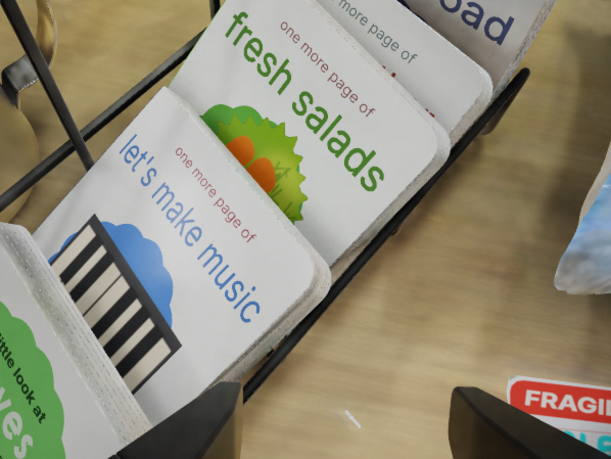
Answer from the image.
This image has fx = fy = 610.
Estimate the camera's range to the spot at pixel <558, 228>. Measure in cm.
25.5 cm
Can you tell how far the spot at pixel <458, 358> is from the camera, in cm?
22.8 cm
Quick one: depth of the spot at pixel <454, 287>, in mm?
240 mm
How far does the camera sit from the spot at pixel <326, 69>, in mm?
186 mm
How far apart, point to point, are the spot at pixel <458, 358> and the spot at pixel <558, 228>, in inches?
2.9 in
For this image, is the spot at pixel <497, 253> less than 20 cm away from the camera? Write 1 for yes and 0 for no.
0
